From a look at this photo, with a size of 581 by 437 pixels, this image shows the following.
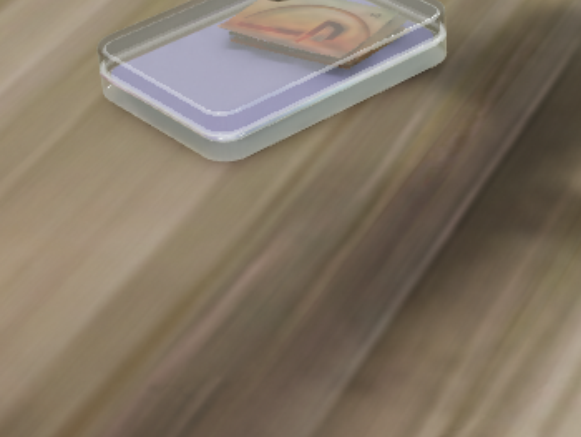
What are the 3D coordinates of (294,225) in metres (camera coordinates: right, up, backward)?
(0.001, -0.002, -0.452)

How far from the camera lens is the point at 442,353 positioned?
406 mm

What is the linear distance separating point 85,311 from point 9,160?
0.073m

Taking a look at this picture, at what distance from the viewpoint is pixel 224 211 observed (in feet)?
1.506

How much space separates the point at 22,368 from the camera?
0.413m

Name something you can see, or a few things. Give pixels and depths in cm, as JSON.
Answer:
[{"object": "hinged plastic container", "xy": [218, 92], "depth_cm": 47.7}]

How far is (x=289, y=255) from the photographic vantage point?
1.449 feet

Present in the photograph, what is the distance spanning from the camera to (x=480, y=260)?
0.434 metres

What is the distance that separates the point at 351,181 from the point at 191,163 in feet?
0.138

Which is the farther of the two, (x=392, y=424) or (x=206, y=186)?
(x=206, y=186)

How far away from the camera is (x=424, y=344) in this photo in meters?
0.409

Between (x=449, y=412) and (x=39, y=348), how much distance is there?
9.3 centimetres

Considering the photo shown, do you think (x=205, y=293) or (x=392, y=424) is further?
(x=205, y=293)

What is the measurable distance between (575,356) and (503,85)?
11.9 cm

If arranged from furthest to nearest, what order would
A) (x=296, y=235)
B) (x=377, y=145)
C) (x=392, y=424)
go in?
1. (x=377, y=145)
2. (x=296, y=235)
3. (x=392, y=424)

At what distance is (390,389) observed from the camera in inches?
15.62

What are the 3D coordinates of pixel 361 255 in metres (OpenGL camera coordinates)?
(0.016, -0.008, -0.439)

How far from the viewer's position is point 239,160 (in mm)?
479
